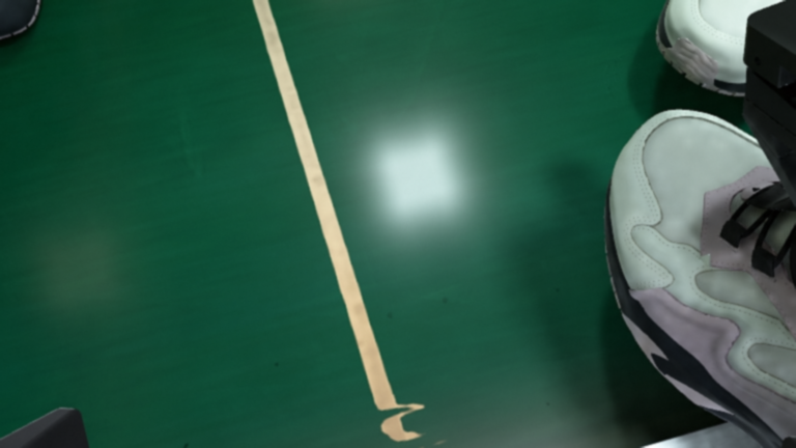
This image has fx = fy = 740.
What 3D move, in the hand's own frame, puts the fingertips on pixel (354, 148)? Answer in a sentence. In the gripper's own frame, the offset from the fingertips to pixel (354, 148) is 4.9 centimeters to the left, 10.4 centimeters down and 38.1 centimeters forward.
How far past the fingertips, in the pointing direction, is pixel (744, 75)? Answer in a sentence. Moving straight along its axis, the tool tip reaches the level of pixel (744, 75) after 33.7 centimeters.
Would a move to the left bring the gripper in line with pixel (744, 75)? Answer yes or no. no
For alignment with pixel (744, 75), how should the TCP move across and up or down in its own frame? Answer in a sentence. To center pixel (744, 75) on the tool axis, the gripper moves 17.6 centimeters to the right and 3.9 centimeters down.
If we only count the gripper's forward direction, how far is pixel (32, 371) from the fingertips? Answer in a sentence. Depth-wise, along the approach, pixel (32, 371) lies in front of the fingers by 25.9 centimeters.
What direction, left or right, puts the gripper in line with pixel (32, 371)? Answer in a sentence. Pixel (32, 371) is positioned to the gripper's left.
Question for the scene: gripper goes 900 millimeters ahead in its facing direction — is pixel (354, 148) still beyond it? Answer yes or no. no
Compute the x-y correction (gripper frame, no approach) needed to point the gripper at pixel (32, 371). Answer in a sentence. Aligning the claw with pixel (32, 371) in the end effector's frame takes 23.1 centimeters to the left and 20.0 centimeters down.
